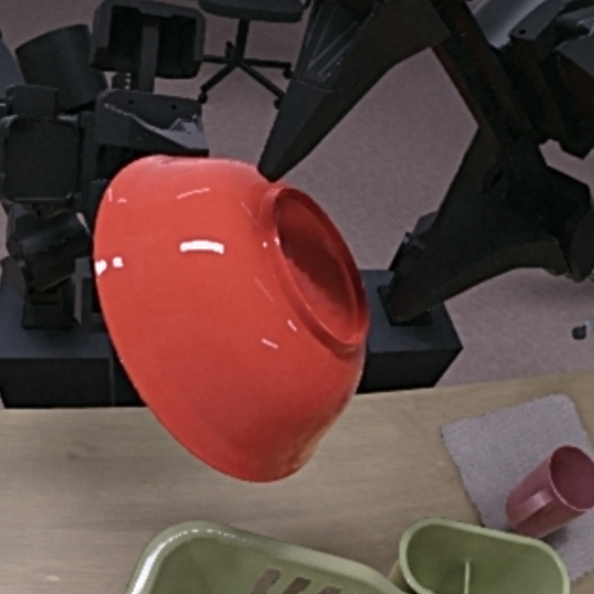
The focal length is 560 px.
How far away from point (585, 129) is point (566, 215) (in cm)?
6.1

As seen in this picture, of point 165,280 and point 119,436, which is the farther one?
point 119,436

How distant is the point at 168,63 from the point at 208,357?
0.204 meters

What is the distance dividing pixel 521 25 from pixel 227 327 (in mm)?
143

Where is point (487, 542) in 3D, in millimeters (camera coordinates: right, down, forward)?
(152, 187, 386)

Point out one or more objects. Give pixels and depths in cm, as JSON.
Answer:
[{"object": "red bowl", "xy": [234, 330], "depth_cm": 17.3}, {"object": "light green cutlery holder", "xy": [481, 559], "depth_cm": 39.8}, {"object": "pink cup", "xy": [528, 502], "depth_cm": 49.1}]

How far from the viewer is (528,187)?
0.226 meters

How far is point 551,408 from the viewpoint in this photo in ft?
2.229

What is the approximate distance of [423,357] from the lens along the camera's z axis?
71.3cm

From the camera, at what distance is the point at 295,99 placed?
0.176m

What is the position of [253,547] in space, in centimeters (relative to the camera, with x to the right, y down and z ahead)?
(-2.2, 14.4, 29.7)

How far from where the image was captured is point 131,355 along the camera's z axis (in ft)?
0.554

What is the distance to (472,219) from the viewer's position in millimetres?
242

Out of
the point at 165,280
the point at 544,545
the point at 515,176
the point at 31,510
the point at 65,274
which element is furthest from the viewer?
the point at 65,274

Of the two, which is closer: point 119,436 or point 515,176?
point 515,176

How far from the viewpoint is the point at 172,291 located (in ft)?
0.564

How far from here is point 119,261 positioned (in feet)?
0.575

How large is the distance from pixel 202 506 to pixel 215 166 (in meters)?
0.386
